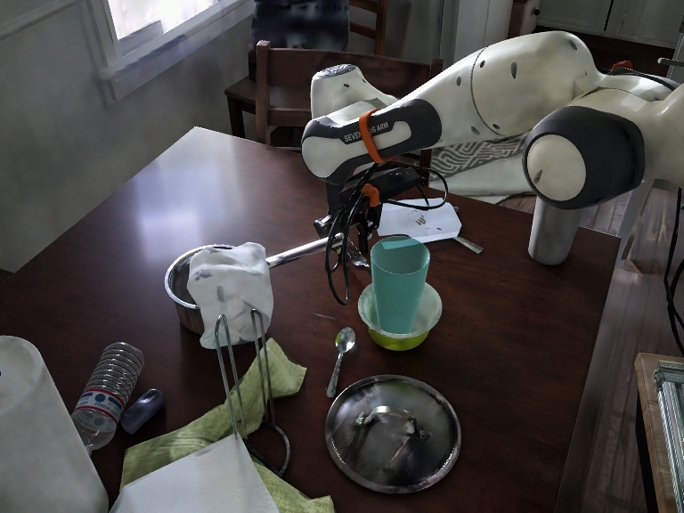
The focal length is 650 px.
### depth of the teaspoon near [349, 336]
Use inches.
42 in.

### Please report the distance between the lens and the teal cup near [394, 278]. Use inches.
37 in.

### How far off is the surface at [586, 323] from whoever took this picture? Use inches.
43 in.

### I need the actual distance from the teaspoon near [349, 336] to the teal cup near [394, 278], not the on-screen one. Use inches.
7 in.

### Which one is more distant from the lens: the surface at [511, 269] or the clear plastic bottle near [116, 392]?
The surface at [511, 269].

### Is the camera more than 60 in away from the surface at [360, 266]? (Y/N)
N.

